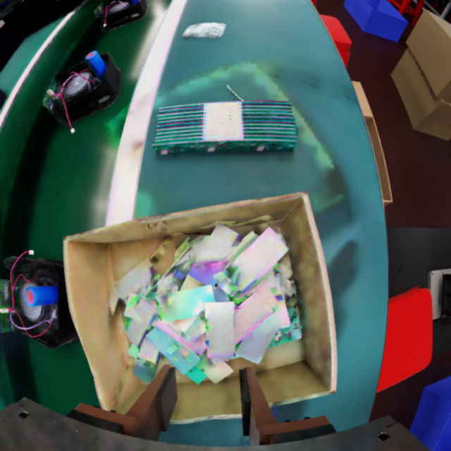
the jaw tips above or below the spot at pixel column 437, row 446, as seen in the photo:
above
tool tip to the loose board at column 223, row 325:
8.0cm
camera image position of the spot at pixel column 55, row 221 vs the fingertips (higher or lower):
higher
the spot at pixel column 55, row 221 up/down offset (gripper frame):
12.1cm up
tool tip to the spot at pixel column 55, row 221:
30.2cm
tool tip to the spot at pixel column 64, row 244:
16.7cm
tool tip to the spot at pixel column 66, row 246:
16.4cm
